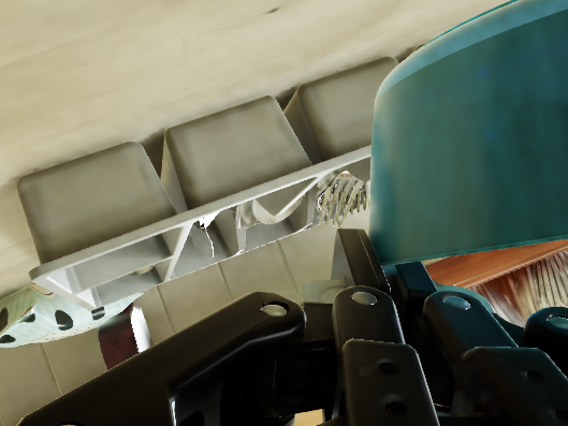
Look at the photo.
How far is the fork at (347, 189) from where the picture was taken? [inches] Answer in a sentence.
I'd say 18.6 inches.
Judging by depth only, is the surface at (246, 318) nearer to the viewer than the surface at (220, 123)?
Yes
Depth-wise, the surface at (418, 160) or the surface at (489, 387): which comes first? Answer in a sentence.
Pretty sure it's the surface at (489, 387).
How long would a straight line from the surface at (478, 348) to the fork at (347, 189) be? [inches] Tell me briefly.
Straight line: 14.6 inches.
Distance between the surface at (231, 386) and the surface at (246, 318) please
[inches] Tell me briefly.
Looks like 0.8 inches.
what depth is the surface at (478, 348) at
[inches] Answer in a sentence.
I'd estimate 4.1 inches.
